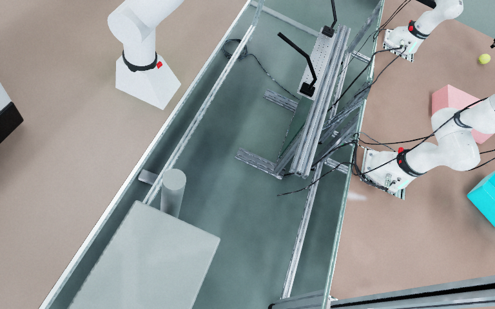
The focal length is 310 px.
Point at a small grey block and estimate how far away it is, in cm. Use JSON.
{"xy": [151, 178], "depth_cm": 189.2}
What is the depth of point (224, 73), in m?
2.32
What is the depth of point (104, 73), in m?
1.33
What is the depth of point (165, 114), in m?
1.31
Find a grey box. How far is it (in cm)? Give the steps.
Pixel: (173, 274)
Opposite edges: (114, 233), (200, 287)
Apparent size = √((200 − 114)² + (287 − 233)²) = 102 px
Actual size ≈ 36.8 cm
Depth = focal length × actual size ÷ apparent size = 310 × 36.8 ÷ 102 = 111.8 cm
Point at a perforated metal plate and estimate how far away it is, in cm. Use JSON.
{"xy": [325, 69], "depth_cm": 170.2}
